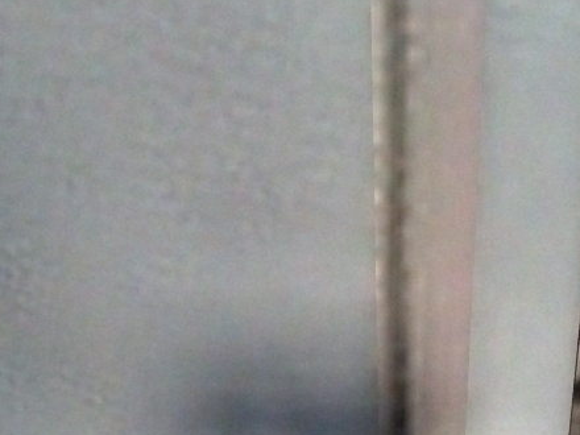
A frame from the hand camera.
From where the picture was taken, the surface at 476,348 is about 122 mm away.
The estimated depth of the surface at 467,327 from the camera is 120 mm.
The vector from the surface at 476,348 to the surface at 187,389 has a length of 51 mm.
From the lens, the surface at 187,389 is about 133 mm away.
The surface at 73,50 lies at roughly 123 mm from the camera.
The distance from the camera to the surface at 293,150 is 120 mm.
The estimated depth of the surface at 487,429 from the camera is 125 mm.
As far as I can tell, the surface at 541,253 is 116 mm from the camera.
